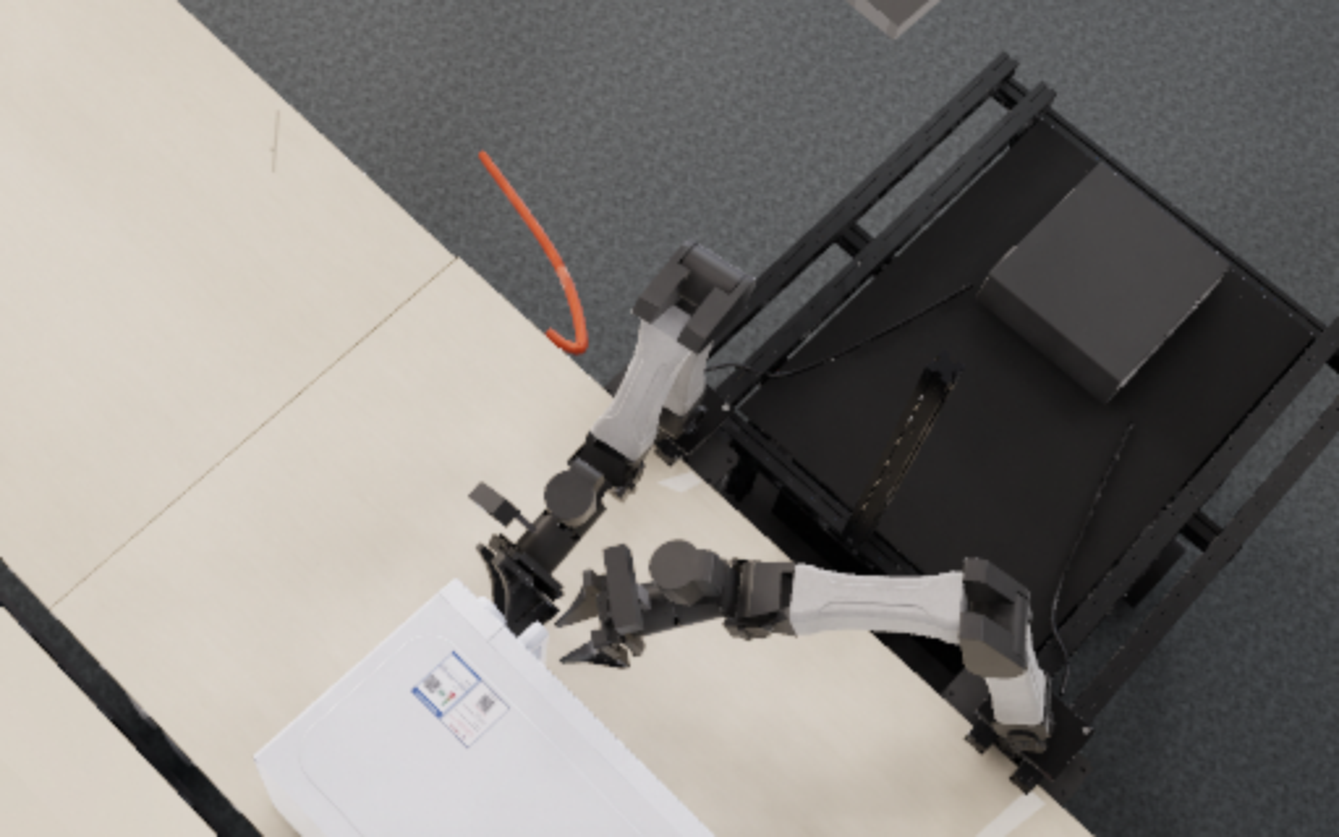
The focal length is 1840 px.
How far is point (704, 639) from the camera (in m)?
2.305
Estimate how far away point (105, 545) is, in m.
2.280
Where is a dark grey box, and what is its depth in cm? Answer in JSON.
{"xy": [1102, 257], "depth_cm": 251.1}
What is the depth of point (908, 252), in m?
2.566
